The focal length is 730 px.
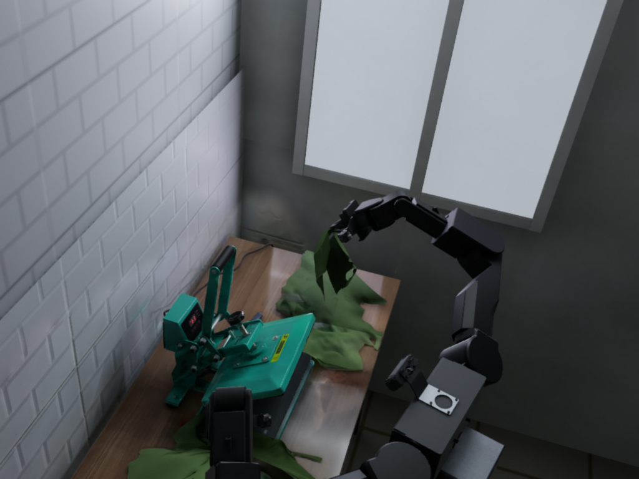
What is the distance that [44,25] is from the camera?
130.7 cm

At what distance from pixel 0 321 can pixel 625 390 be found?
7.266 feet

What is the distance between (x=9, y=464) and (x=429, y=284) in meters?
1.575

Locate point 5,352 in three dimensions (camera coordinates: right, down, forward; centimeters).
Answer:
(-61.2, 22.0, 143.2)

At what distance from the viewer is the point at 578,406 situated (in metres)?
2.816

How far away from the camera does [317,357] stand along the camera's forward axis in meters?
2.138

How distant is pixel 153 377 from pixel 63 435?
33.3 centimetres

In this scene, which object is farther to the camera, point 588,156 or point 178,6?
point 588,156

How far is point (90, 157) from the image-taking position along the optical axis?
1.587 m

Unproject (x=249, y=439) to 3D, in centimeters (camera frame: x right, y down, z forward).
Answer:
(-13.4, 38.3, 140.7)

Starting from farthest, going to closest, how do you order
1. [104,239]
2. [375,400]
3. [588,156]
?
[375,400], [588,156], [104,239]

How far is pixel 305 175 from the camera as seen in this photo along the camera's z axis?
8.325ft

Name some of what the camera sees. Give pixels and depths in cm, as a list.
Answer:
- teal heat press (277, 387): 176.0 cm
- green fabric garment (277, 450): 184.8 cm

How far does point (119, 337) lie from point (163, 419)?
0.808ft

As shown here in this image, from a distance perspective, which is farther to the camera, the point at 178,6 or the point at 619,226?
the point at 619,226

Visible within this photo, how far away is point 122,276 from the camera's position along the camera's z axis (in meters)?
1.869

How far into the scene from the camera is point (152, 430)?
75.16 inches

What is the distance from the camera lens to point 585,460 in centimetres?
291.1
